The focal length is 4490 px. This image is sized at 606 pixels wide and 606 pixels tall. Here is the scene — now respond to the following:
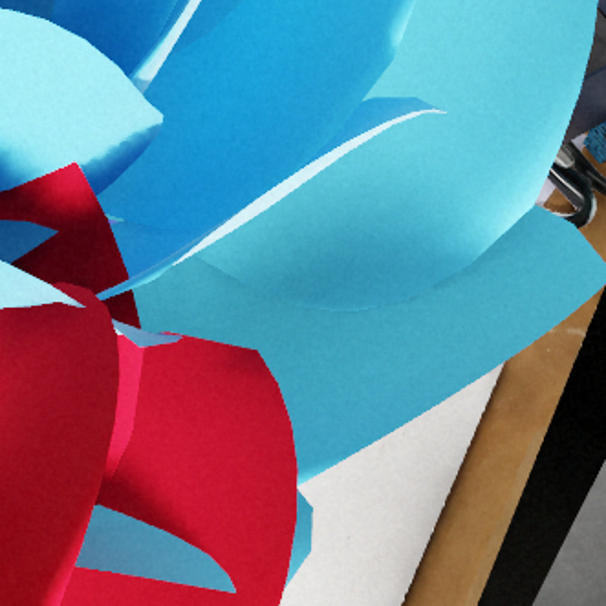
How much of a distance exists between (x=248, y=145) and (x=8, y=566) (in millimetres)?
207

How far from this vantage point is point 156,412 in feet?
4.461

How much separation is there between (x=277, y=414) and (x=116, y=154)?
0.100 metres

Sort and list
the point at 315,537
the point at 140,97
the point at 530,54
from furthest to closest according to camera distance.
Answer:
the point at 315,537, the point at 530,54, the point at 140,97

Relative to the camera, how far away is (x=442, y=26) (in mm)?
1469

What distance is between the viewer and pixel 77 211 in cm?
136.3

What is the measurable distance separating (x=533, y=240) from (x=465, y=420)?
3.344ft

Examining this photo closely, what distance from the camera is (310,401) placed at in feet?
4.522

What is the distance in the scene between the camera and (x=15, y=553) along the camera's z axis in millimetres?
1269

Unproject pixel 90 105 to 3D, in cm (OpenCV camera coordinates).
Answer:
(-6.2, -5.8, 132.2)

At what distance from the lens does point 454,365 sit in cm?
136.1

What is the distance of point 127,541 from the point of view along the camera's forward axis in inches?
52.10

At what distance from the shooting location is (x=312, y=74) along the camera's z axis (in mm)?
1405

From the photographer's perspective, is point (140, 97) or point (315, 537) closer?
point (140, 97)

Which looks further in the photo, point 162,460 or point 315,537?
point 315,537

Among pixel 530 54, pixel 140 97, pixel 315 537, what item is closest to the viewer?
pixel 140 97

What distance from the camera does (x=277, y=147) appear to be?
4.604ft

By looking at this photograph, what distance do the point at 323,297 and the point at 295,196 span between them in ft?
0.150

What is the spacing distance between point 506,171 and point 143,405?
14.5cm

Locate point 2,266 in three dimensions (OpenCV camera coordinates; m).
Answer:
(-0.084, -0.010, 1.260)

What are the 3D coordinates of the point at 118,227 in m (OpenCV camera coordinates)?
(-0.060, -0.024, 1.455)

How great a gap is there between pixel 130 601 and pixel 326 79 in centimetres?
18.0
